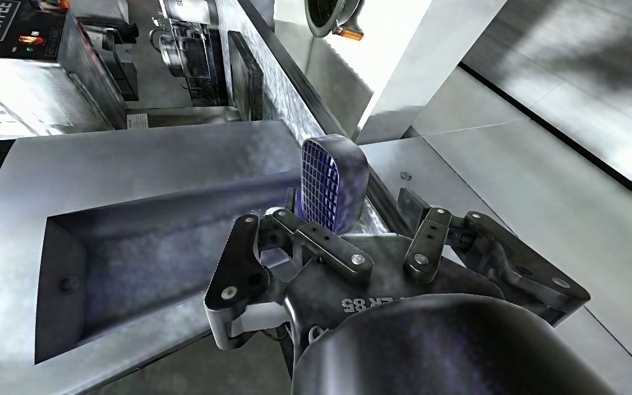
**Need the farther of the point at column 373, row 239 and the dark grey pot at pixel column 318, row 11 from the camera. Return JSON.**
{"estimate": "dark grey pot at pixel column 318, row 11"}

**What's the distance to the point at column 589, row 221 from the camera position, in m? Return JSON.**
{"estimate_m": 0.36}

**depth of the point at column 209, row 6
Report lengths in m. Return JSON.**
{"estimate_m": 0.70}

